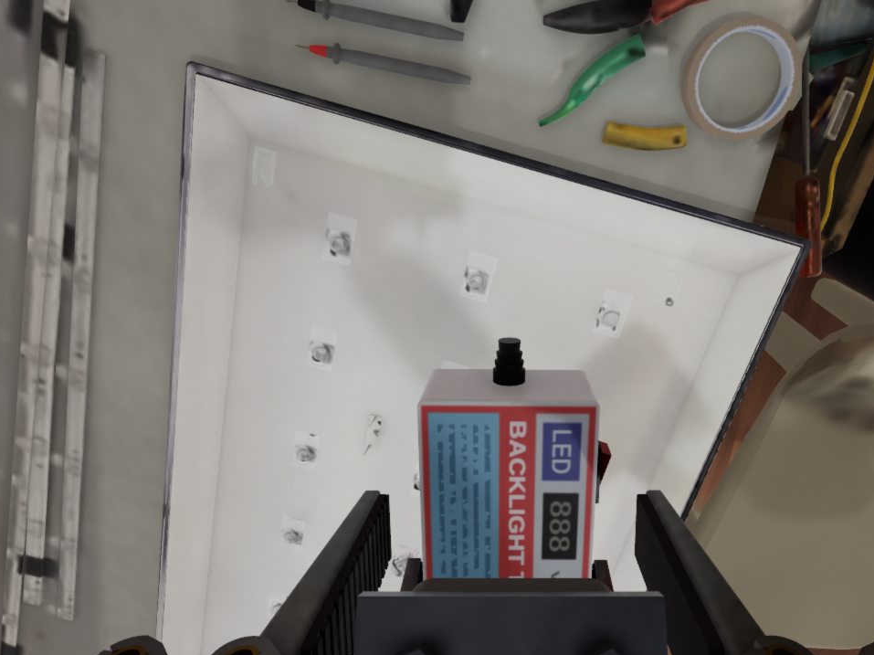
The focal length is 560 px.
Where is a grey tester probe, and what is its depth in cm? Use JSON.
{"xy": [394, 21], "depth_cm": 42.9}
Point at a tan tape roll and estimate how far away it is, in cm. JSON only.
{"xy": [711, 38], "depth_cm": 42.6}
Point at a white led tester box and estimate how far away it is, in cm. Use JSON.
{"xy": [475, 435], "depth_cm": 17.3}
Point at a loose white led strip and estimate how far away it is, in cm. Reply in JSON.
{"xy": [46, 99], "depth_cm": 45.7}
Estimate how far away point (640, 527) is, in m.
0.161
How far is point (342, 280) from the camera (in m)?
0.516
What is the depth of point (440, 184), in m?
0.480
